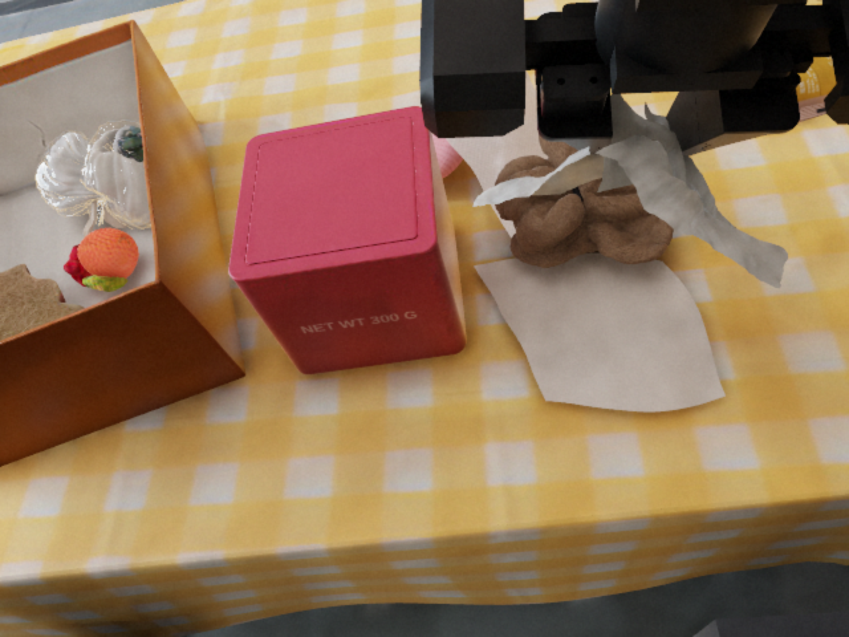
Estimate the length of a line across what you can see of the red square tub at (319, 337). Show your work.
Real size ≈ 13.5 cm
Opposite edges: (289, 359), (454, 234)
Apparent size = √((454 − 289)² + (359 − 234)²) = 207 px
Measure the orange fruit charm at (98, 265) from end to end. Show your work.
Real size ≈ 4.9 cm
Opposite edges: (88, 287), (117, 229)
Apparent size = √((117 − 88)² + (287 − 229)²) = 65 px
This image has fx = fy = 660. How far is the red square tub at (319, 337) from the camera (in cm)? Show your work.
Distance from the camera = focal length × real size ÷ apparent size = 660 × 13.5 ÷ 207 = 43.0 cm
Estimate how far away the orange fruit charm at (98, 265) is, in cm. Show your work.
Distance from the camera = focal length × real size ÷ apparent size = 660 × 4.9 ÷ 65 = 49.8 cm
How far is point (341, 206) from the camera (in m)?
0.368
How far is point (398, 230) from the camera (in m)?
0.351
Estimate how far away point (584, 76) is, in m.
0.245
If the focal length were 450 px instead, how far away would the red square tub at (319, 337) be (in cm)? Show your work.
Distance from the camera = focal length × real size ÷ apparent size = 450 × 13.5 ÷ 207 = 29.3 cm
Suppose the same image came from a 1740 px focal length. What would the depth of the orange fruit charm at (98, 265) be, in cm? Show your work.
Distance from the camera = focal length × real size ÷ apparent size = 1740 × 4.9 ÷ 65 = 131.2 cm
